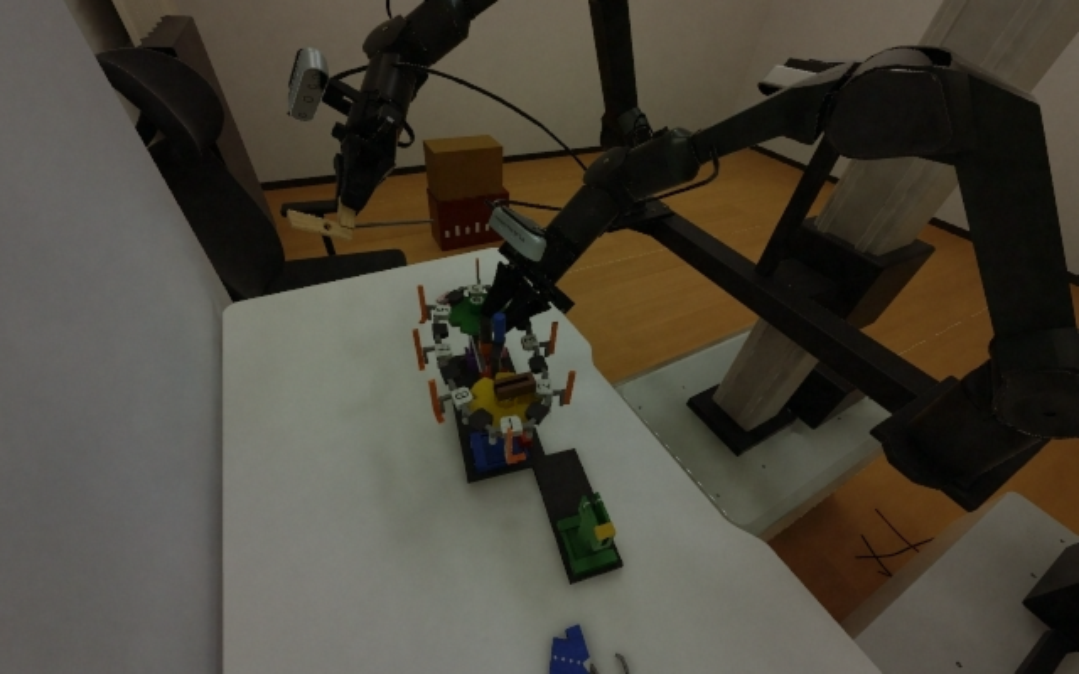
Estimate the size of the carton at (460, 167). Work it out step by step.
Actual size ≈ 39.7 cm
Edges: (426, 171), (502, 163)
Size in pixels = √((502 − 426)² + (171 − 163)²) = 76 px
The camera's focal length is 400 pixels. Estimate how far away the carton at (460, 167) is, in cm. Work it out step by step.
Distance from the camera = focal length × actual size ÷ size in pixels = 400 × 39.7 ÷ 76 = 208.9 cm
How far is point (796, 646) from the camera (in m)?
0.442
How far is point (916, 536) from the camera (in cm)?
129.8
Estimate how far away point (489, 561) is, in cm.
48.1
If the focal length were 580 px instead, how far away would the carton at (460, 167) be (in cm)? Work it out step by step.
Distance from the camera = focal length × actual size ÷ size in pixels = 580 × 39.7 ÷ 76 = 303.0 cm
